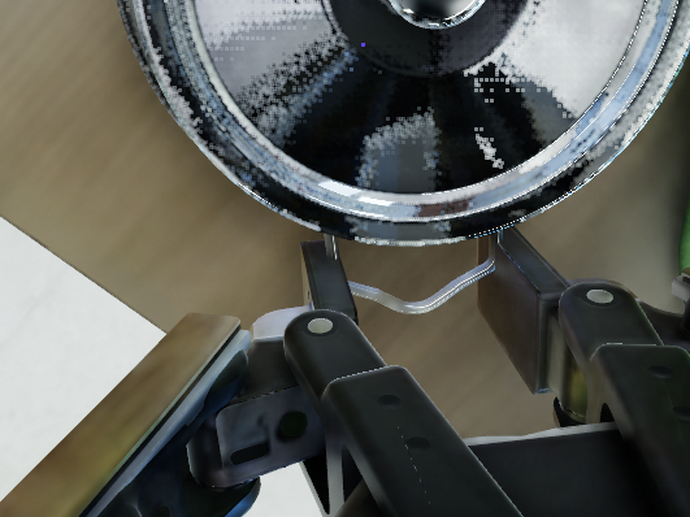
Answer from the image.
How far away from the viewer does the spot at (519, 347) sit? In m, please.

Roughly 0.153 meters.

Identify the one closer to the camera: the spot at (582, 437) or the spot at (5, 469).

The spot at (582, 437).

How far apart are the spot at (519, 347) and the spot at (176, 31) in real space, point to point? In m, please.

Roughly 0.087 meters.

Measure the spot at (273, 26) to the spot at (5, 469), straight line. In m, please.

Roughly 1.068 meters.

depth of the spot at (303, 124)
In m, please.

Roughly 0.138 meters.

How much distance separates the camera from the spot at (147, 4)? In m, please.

Roughly 0.126 meters.

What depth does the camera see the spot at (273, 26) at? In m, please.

Roughly 0.131 meters.

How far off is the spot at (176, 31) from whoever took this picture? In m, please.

Roughly 0.128 meters.

